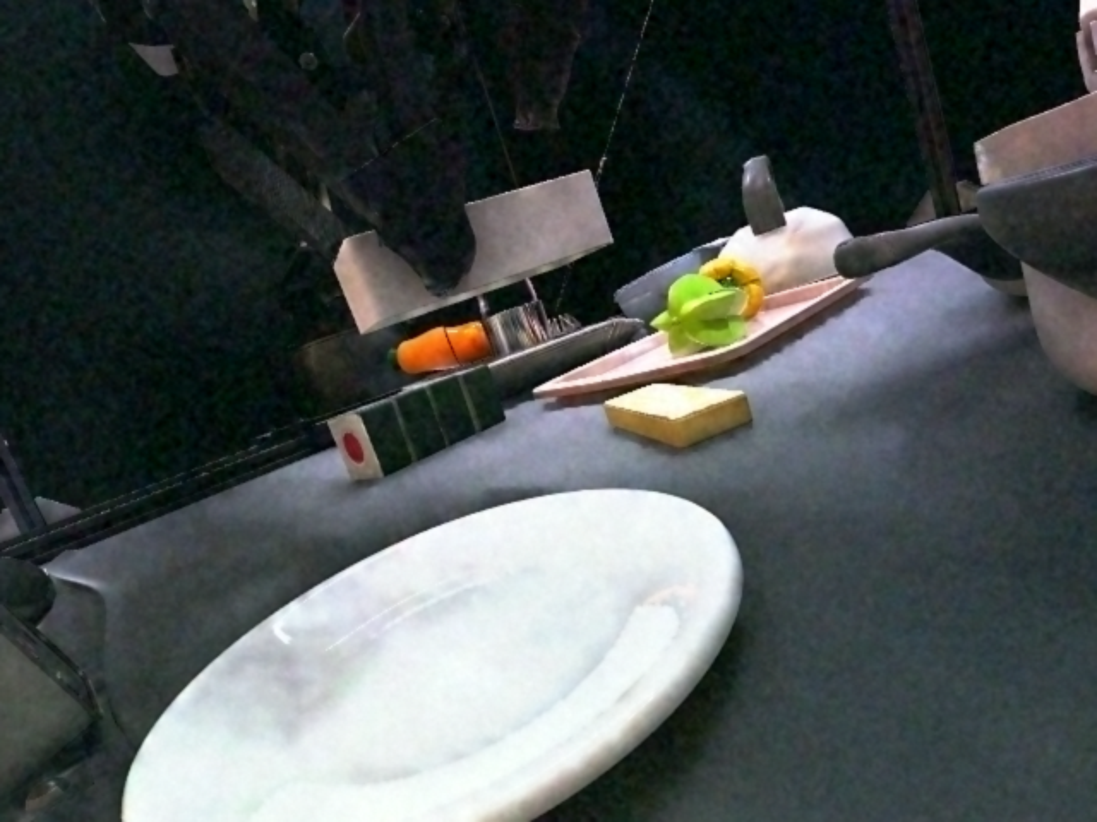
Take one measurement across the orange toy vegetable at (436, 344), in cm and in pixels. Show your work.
Real size ≈ 3.7 cm
Edge pixels: (434, 329), (441, 369)
Size in the image = √((441 - 434)² + (369 - 329)²) = 41 px
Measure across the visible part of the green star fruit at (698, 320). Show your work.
Real size ≈ 4.1 cm
Edge pixels: (668, 309), (731, 333)
Size in the image = √((731 - 668)² + (333 - 309)²) = 67 px
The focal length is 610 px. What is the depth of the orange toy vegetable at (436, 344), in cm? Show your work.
Depth = focal length × real size / size in the image = 610 × 3.7 / 41 = 55.0 cm
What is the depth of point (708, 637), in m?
0.074
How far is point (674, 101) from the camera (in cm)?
78.5
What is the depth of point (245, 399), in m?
0.772
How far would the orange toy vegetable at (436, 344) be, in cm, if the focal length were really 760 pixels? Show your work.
Depth = focal length × real size / size in the image = 760 × 3.7 / 41 = 68.6 cm
